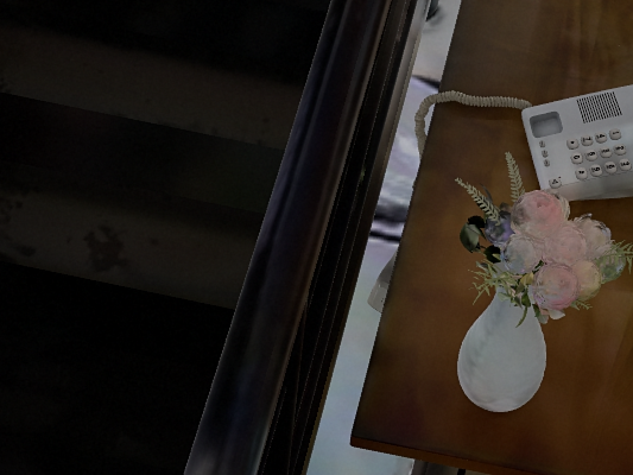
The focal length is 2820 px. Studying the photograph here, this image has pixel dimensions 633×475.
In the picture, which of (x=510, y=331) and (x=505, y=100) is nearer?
(x=510, y=331)

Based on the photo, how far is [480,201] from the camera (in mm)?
3170

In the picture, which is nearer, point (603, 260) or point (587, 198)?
point (603, 260)

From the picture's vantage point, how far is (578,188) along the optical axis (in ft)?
11.796

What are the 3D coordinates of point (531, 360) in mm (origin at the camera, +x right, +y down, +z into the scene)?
(251, 144, 3298)

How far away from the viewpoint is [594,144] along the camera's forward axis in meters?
3.638

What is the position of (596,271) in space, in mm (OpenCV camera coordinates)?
(312, 38, 3142)

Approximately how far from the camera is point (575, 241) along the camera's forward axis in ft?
10.330

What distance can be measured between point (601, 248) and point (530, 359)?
196 millimetres

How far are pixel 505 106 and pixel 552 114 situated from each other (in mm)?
68

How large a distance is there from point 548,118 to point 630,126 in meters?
0.112

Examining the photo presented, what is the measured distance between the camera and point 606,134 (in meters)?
3.646

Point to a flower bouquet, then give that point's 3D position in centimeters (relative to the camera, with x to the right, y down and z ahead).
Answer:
[518, 232], at (22.7, -0.6, 317.5)

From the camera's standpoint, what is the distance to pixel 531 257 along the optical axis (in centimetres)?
313.6

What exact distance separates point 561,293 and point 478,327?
215 millimetres

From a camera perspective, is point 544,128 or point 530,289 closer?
point 530,289

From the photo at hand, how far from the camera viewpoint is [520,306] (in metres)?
3.174

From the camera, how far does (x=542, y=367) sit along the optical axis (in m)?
3.324

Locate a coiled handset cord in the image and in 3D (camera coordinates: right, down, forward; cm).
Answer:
(425,109), at (14.5, -16.9, 373.8)
